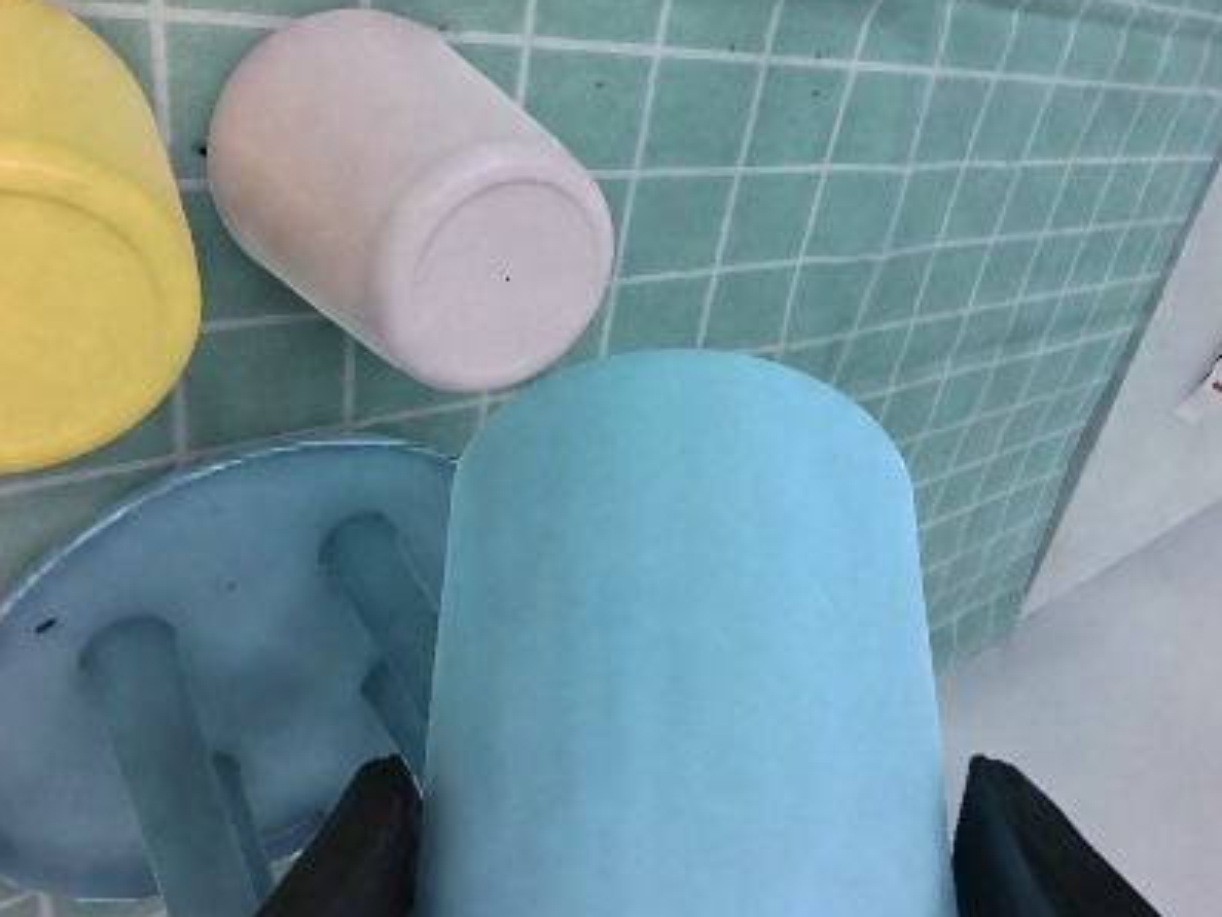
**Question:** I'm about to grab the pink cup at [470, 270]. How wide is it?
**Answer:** approximately 6.2 centimeters

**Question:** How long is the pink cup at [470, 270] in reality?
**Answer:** approximately 10.1 centimeters

